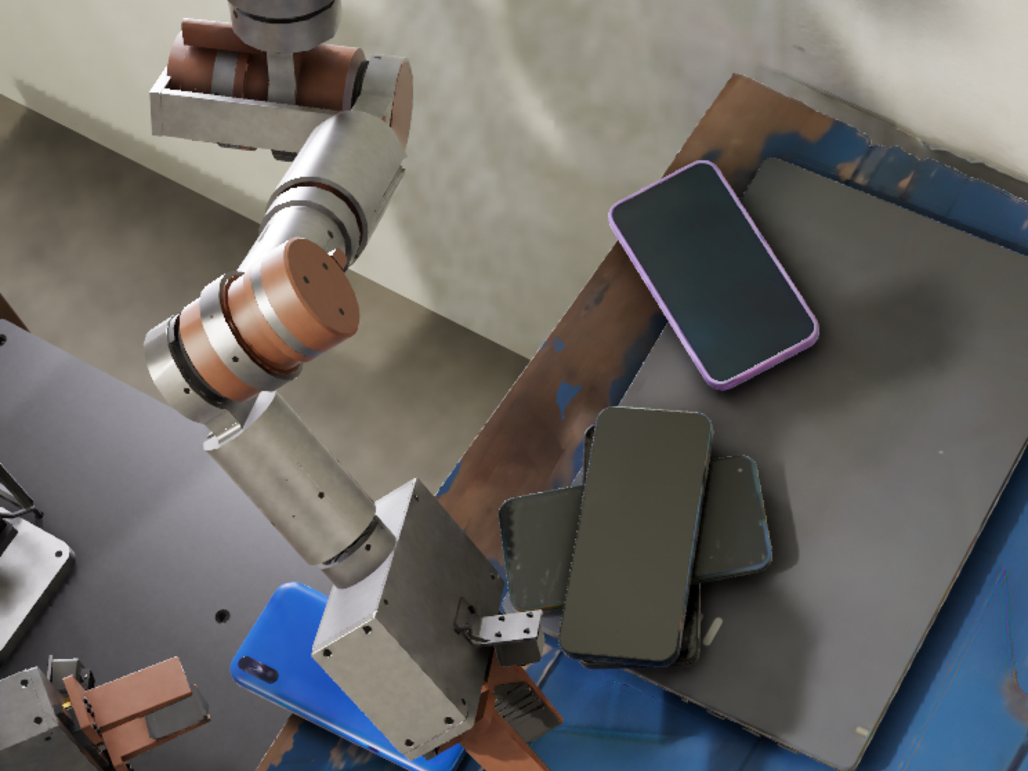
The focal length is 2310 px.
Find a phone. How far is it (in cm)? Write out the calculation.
Position in the image: (715, 314)
Opposite edges: (660, 307), (766, 241)
Apparent size = √((766 - 660)² + (307 - 241)²) = 125 px
Real size ≈ 8.2 cm
Depth = focal length × real size / apparent size = 2310 × 8.2 / 125 = 151.5 cm
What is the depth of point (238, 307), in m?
1.138
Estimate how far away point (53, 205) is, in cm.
252.2
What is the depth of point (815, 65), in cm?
158.9
